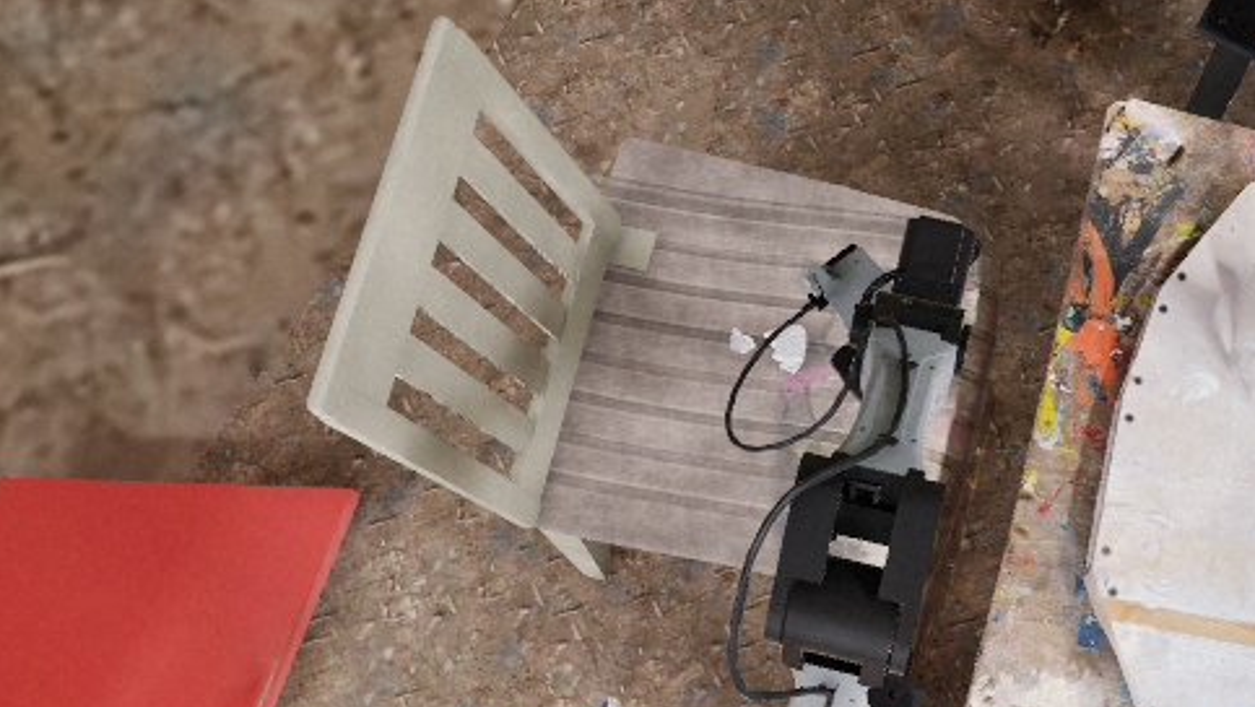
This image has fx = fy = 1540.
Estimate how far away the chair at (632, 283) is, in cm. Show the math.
True size ~ 42.2 cm
Edges: (536, 527), (685, 150)
Size in the image = sqrt((685 - 536)**2 + (527 - 150)**2) = 405 px
Depth = focal length * true size / size in the image = 1540 * 42.2 / 405 = 160.5 cm
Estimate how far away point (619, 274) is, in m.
1.605
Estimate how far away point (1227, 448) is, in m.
1.339
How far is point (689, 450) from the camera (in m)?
1.536
